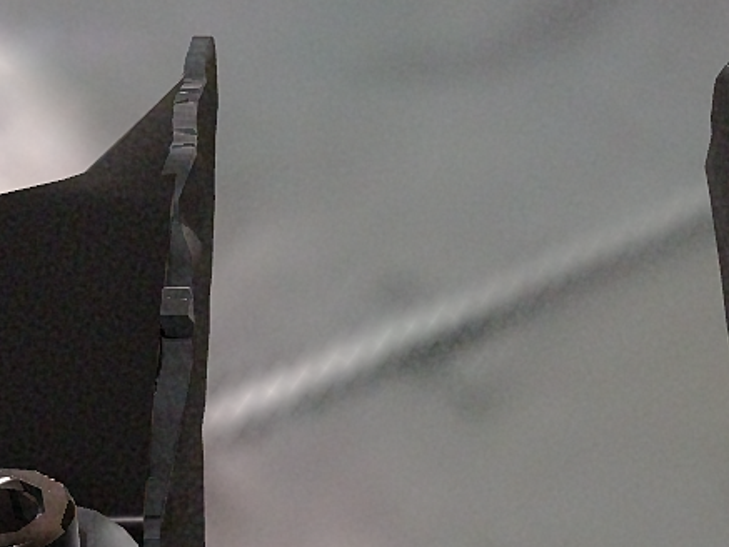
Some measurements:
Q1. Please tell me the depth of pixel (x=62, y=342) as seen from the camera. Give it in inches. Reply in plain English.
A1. The distance from the camera to pixel (x=62, y=342) is 3.3 inches.

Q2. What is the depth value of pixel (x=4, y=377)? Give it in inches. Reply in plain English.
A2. Seen from the camera, pixel (x=4, y=377) lies at a depth of 3.2 inches.

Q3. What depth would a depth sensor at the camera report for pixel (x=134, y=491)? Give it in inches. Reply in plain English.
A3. The camera is separated from pixel (x=134, y=491) by 2.9 inches.

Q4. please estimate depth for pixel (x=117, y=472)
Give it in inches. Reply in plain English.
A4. The distance from the camera to pixel (x=117, y=472) is 3.0 inches.

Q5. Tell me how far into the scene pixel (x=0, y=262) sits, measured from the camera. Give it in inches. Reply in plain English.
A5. The distance between the lens and pixel (x=0, y=262) is 3.5 inches.

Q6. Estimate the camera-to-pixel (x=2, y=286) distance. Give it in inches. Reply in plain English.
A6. Looking through the camera, pixel (x=2, y=286) is about 3.5 inches away.

